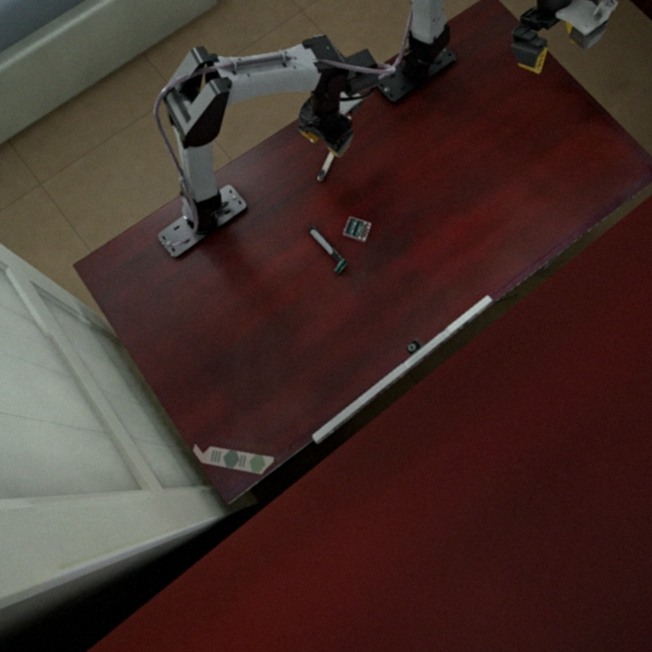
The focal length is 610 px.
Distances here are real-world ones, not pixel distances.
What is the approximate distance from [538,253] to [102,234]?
4.962ft

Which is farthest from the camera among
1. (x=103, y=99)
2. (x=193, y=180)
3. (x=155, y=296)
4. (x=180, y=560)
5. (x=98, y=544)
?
(x=103, y=99)

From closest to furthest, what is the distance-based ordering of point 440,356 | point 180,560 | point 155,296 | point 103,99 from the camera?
point 155,296, point 180,560, point 440,356, point 103,99

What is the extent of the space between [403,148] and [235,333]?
22.66 inches

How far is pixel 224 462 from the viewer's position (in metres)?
1.224

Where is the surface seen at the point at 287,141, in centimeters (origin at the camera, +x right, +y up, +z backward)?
(-8.9, 42.7, -140.1)

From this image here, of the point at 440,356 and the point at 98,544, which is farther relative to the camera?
the point at 440,356

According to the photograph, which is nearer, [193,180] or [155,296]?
[193,180]

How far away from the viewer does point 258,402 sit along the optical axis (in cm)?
125.5

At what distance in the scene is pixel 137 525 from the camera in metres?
0.740

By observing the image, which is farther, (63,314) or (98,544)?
(63,314)

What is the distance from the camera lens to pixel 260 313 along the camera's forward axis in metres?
1.301

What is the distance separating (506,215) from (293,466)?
3.454 feet

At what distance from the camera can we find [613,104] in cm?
227.4

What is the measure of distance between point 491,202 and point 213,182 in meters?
0.621

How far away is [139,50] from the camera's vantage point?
2307 millimetres

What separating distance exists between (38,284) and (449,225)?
846 millimetres

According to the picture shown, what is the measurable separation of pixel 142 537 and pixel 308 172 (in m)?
0.910

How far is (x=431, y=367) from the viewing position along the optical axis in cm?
203.3

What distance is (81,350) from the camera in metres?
1.095

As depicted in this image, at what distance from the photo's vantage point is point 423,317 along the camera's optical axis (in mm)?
1299

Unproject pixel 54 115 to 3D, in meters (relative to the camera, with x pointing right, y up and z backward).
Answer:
(-1.016, 0.786, -2.265)

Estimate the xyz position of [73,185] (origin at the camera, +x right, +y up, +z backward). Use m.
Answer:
(-0.917, 0.511, -2.196)
